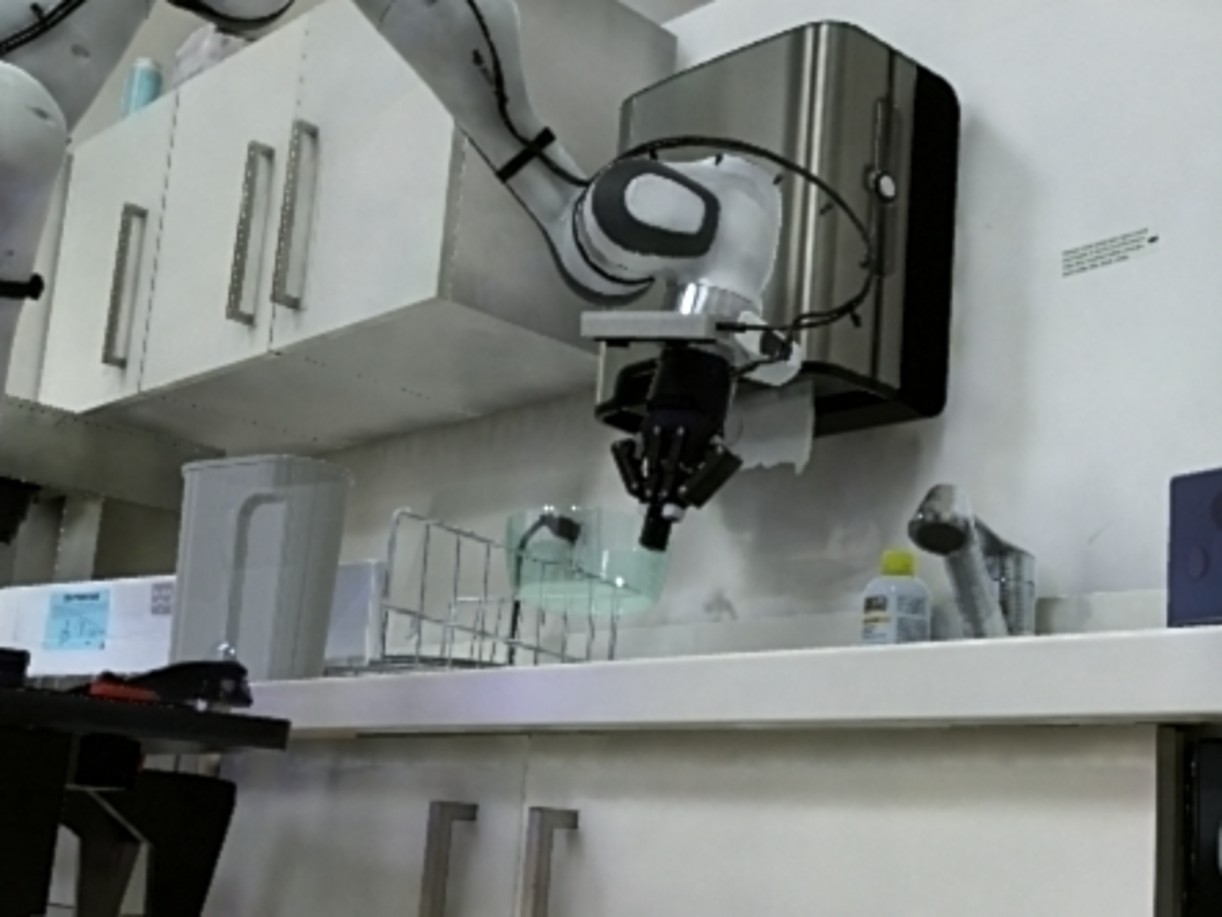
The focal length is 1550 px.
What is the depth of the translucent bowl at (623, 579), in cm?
134.0
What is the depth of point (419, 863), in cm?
106.9
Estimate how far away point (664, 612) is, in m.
1.83
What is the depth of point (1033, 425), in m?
1.53
